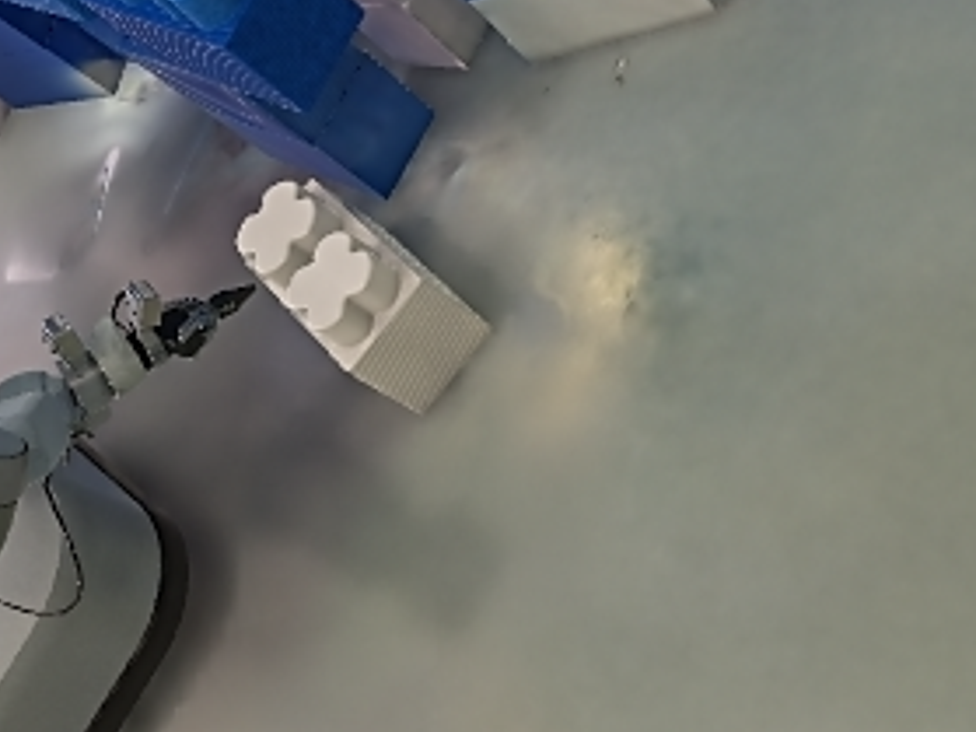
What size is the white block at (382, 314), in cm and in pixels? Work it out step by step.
Real span: about 33.7 cm
Opposite edges: (262, 204), (451, 378)
Span in the image = sqrt((451 - 262)^2 + (378 - 204)^2) = 257 px
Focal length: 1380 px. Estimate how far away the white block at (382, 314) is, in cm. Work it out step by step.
Depth = focal length * real span / span in the image = 1380 * 33.7 / 257 = 181.0 cm
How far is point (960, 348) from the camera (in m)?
1.472
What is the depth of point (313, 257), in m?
1.801
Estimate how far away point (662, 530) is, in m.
1.583
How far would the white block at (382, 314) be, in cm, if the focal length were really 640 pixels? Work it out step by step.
Depth = focal length * real span / span in the image = 640 * 33.7 / 257 = 83.9 cm
